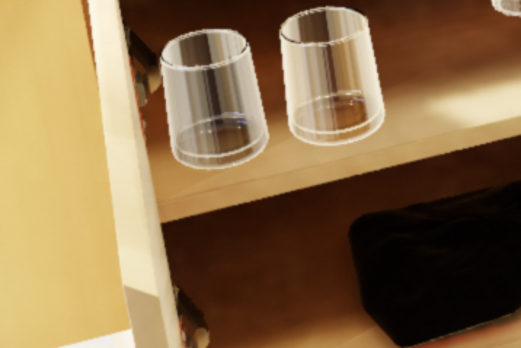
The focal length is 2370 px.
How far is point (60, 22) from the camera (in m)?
1.716
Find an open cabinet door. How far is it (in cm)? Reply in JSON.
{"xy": [146, 252], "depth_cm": 128.5}
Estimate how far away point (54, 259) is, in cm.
179.7
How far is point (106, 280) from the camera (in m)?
1.818
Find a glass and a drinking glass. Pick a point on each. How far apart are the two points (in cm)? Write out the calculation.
Glass: pixel (201, 89), depth ≈ 183.8 cm
Drinking glass: pixel (335, 63), depth ≈ 185.3 cm
Gap across the image ≈ 10.5 cm
Depth gap = 185.3 - 183.8 = 1.5 cm
Distance = sqrt(gap across the image^2 + depth gap^2) = sqrt(10.5^2 + 1.5^2) = 10.6 cm
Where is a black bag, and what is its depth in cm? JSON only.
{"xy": [450, 291], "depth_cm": 201.0}
